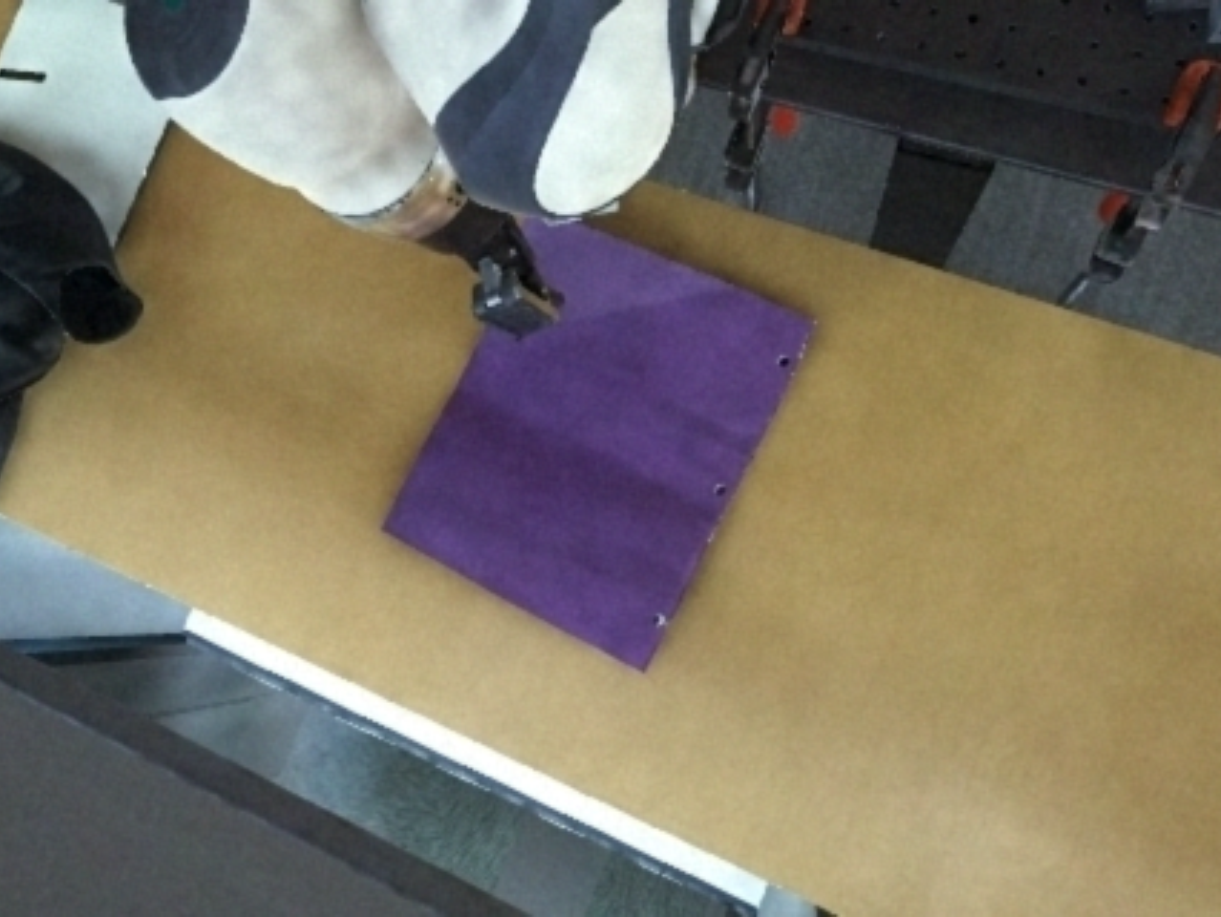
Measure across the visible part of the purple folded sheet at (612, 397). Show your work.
True size ≈ 29.0 cm
Edges: (515, 604), (676, 261)
Size in the image = √((676 - 515)² + (604 - 261)²) = 379 px
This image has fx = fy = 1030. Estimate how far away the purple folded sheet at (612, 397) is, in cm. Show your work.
Distance from the camera = focal length · true size / size in the image = 1030 · 29.0 / 379 = 78.8 cm
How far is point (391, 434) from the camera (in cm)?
84.3
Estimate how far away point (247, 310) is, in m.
0.887
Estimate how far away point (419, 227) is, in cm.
52.0
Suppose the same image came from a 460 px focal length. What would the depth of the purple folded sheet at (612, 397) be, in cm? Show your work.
Distance from the camera = focal length · true size / size in the image = 460 · 29.0 / 379 = 35.2 cm
